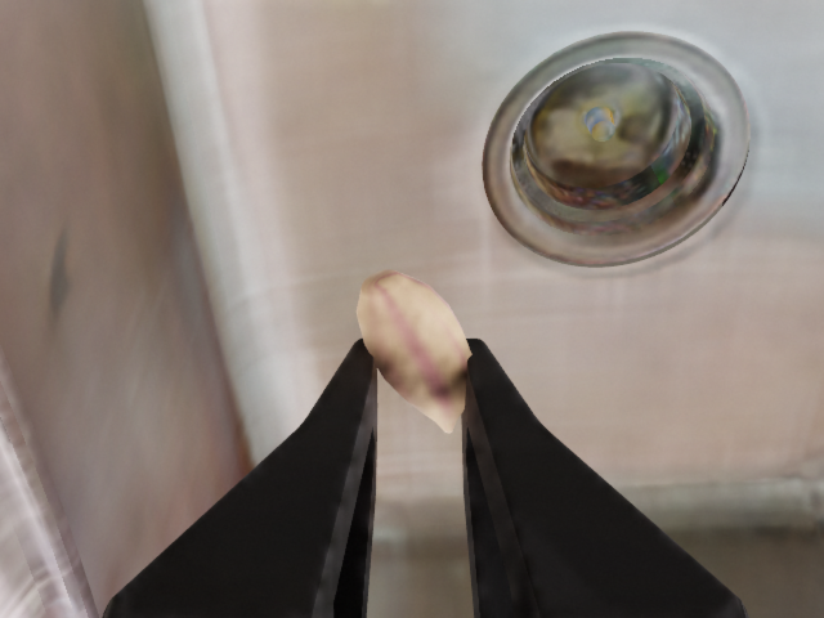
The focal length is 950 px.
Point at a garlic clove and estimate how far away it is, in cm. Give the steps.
Position in the image: (393, 319)
Endpoints: (379, 371), (460, 324)
Size in the image = √((460 − 379)² + (371 − 324)²) = 94 px
Real size ≈ 1.5 cm
Distance from the camera = focal length × real size ÷ size in the image = 950 × 1.5 ÷ 94 = 15.2 cm
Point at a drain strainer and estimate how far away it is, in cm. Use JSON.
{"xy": [658, 139], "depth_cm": 42.0}
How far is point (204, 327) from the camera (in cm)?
37.0
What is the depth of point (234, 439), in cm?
41.7
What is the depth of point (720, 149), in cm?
39.0
